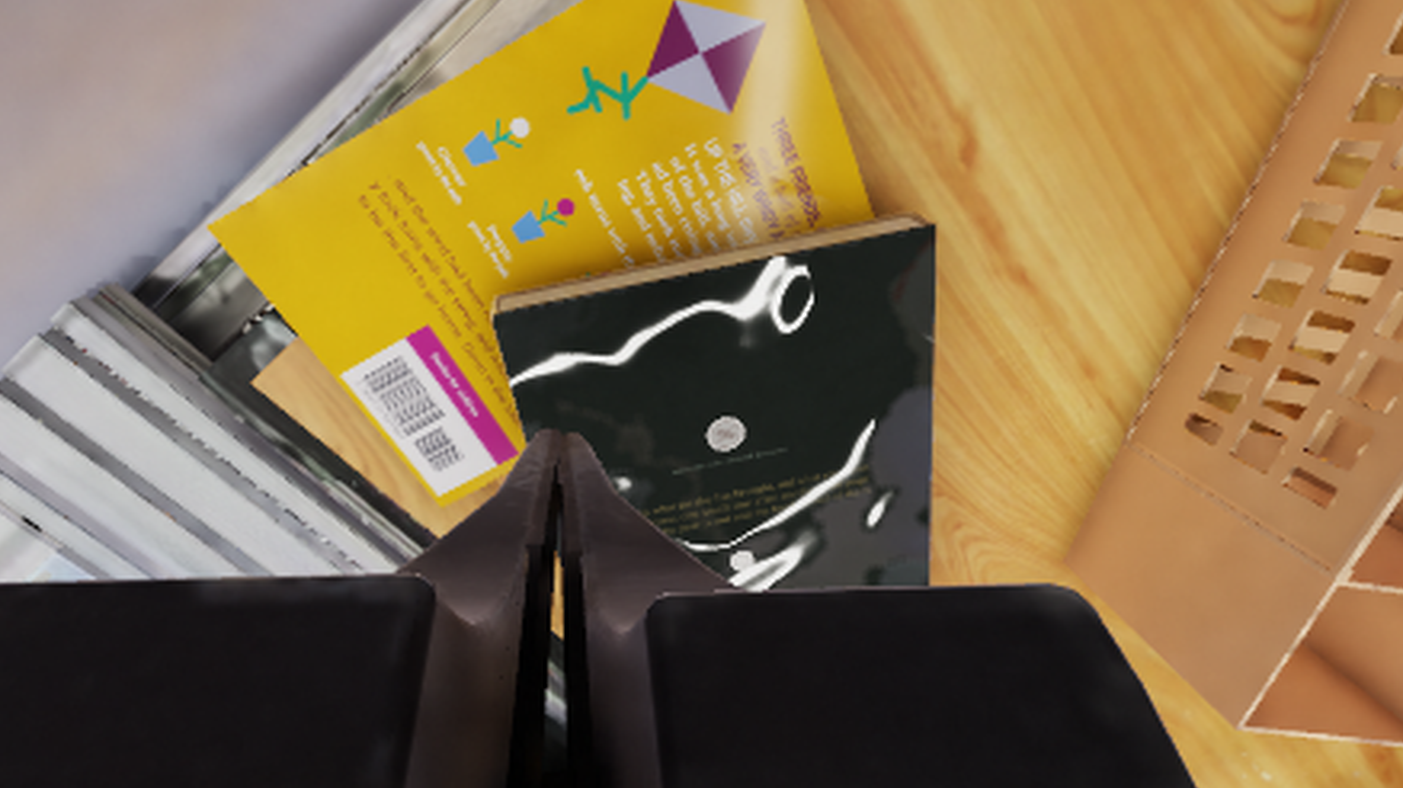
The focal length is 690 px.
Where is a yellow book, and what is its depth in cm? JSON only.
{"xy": [363, 238], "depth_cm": 22.8}
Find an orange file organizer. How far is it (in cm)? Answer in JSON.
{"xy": [1199, 539], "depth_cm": 25.7}
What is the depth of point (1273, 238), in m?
0.25
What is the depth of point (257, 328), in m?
0.27
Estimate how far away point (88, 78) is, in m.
0.14
